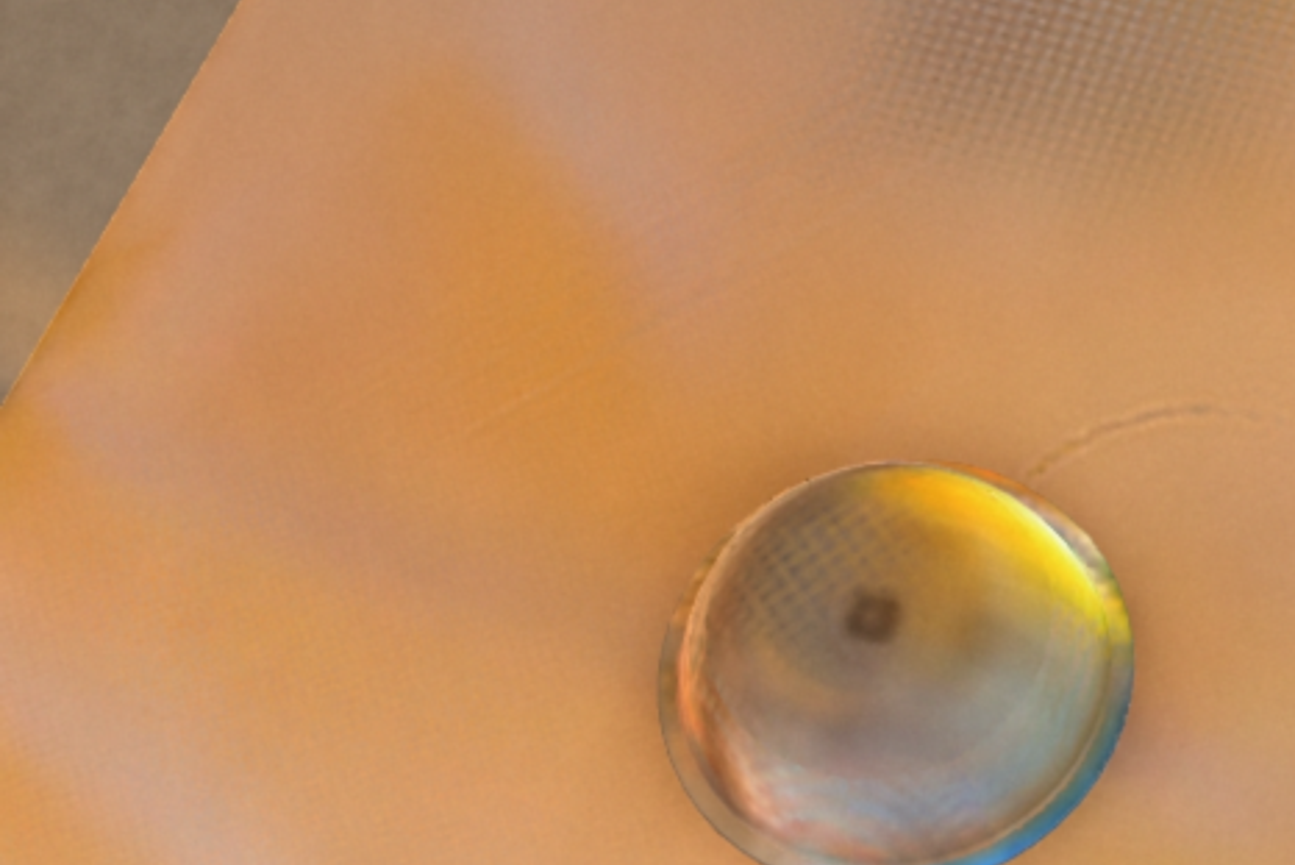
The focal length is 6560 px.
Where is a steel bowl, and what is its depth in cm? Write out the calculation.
Position in the image: (851, 757)
Edges: (659, 677), (1133, 677)
Size in pixels = 1133 - 659 = 474 px
Real size: about 5.7 cm
Depth = focal length * real size / size in pixels = 6560 * 5.7 / 474 = 78.9 cm
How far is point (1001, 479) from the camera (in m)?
0.795
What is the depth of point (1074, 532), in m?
0.790
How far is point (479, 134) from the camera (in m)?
0.828
